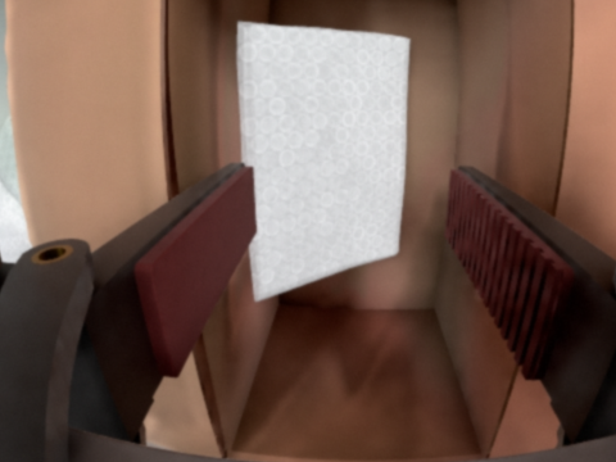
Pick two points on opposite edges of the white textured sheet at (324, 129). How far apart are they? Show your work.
True size: about 12.8 cm
Edges: (324, 28), (324, 277)
Size in pixels = 277 - 28 = 249 px
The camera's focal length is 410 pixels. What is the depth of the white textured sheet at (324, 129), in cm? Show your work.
Distance = focal length * true size / size in pixels = 410 * 12.8 / 249 = 21.1 cm
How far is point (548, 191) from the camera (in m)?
0.11
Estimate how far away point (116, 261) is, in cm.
5.2
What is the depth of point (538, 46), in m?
0.11
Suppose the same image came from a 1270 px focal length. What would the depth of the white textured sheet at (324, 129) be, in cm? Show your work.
Distance = focal length * true size / size in pixels = 1270 * 12.8 / 249 = 65.3 cm
